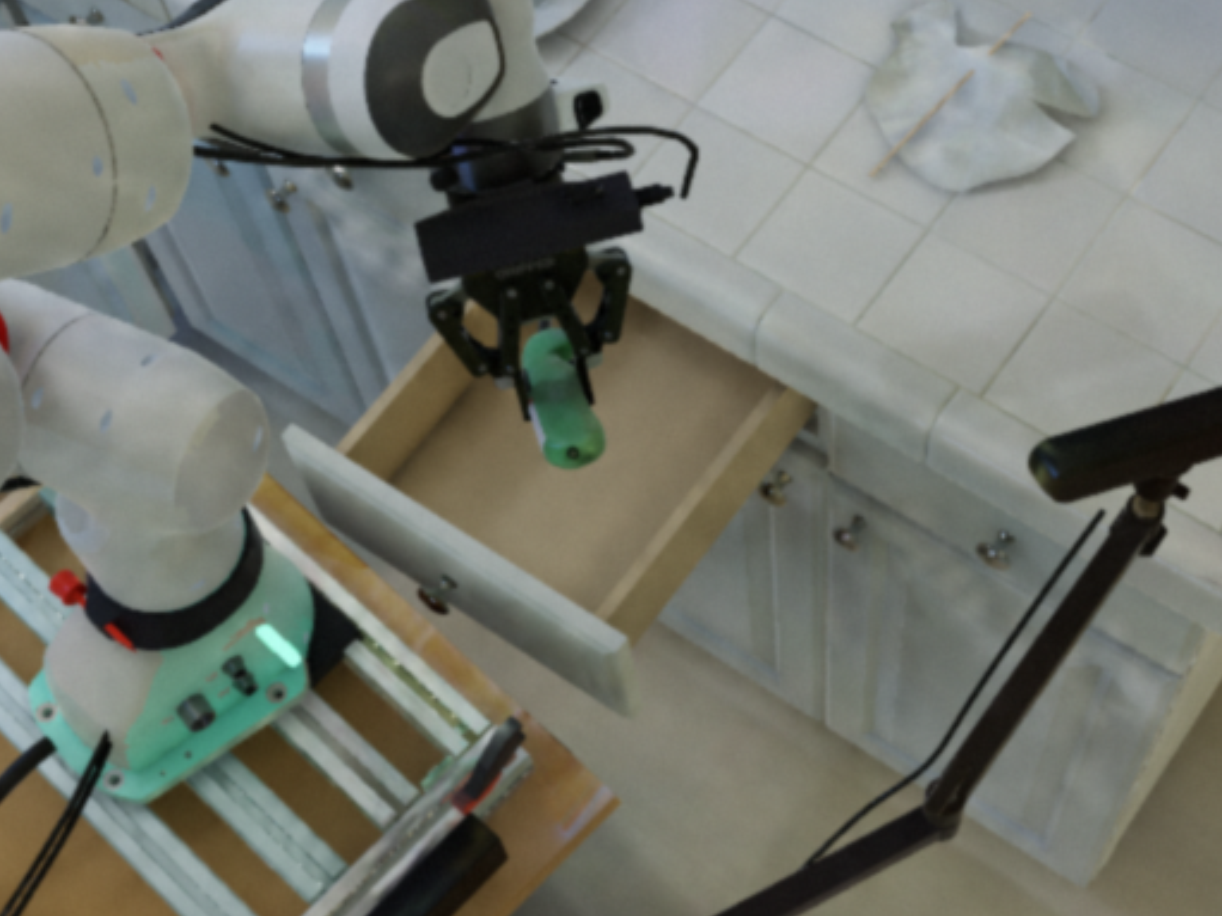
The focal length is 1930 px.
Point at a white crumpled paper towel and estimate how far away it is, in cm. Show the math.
Position in the image: (993, 108)
Endpoints: (882, 63), (1060, 150)
Apparent size = √((1060 - 882)² + (150 - 63)²) = 198 px
True size ≈ 16.2 cm
Depth = focal length × true size / apparent size = 1930 × 16.2 / 198 = 157.9 cm
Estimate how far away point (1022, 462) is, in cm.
140.3
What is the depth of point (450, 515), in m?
1.63
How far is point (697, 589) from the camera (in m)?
2.10
